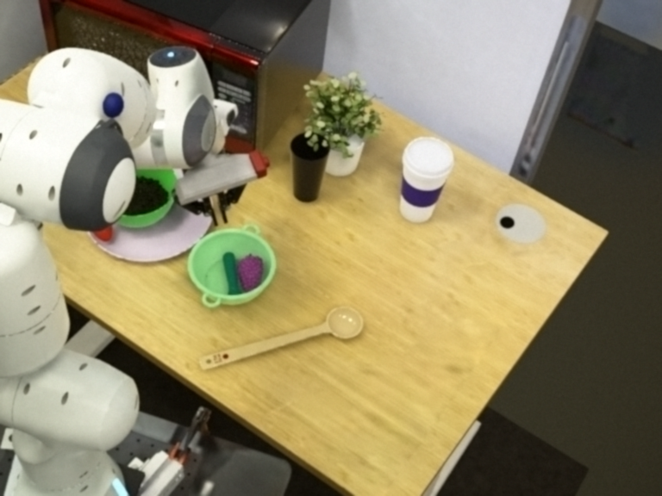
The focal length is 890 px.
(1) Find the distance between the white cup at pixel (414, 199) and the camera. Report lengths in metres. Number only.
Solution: 1.70
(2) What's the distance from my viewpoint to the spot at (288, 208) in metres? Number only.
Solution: 1.76
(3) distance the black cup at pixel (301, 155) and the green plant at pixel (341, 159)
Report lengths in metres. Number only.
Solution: 0.09
